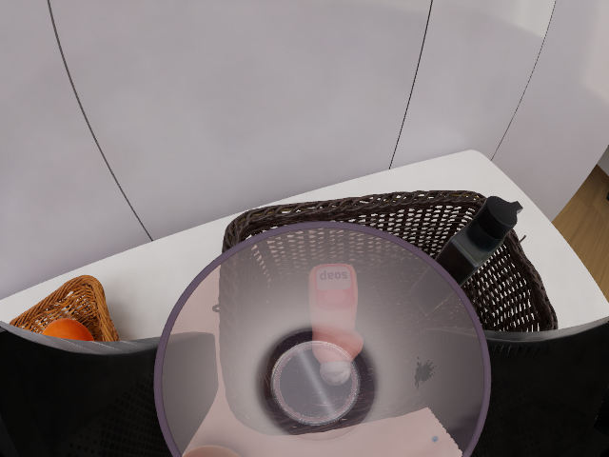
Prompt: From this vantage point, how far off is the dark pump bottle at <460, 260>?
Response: 0.190 m

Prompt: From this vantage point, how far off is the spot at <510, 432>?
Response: 0.030 m

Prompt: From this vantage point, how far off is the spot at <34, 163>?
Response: 0.189 m

